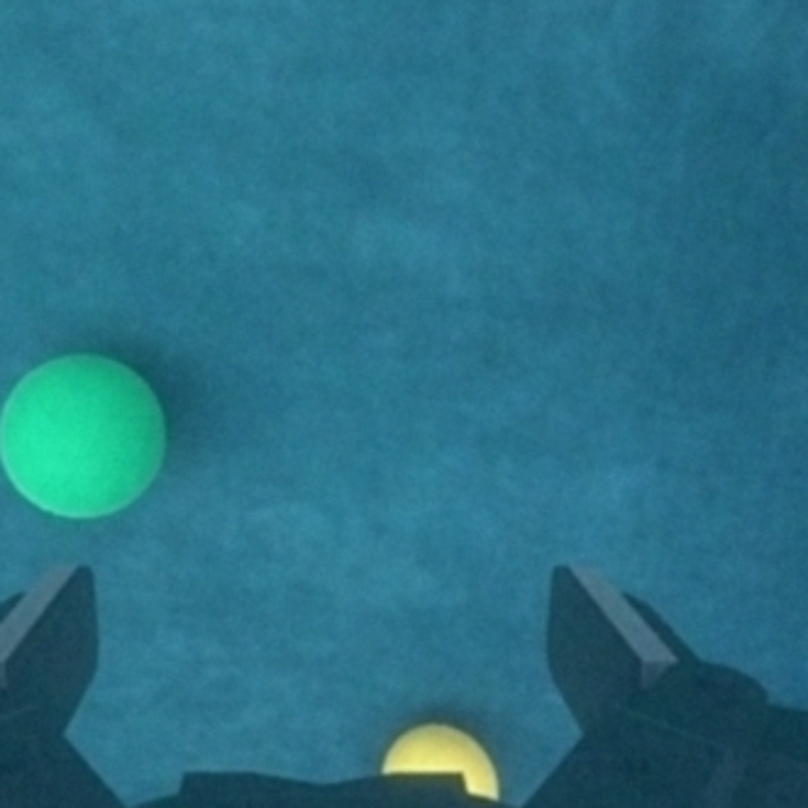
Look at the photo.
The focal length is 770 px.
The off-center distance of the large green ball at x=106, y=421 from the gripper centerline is 7.7 cm to the left.
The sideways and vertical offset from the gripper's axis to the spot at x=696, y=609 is 17.1 cm to the right and 9.3 cm down.
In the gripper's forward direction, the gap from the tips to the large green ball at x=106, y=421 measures 13.1 cm.
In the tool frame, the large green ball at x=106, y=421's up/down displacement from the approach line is 0.7 cm up.
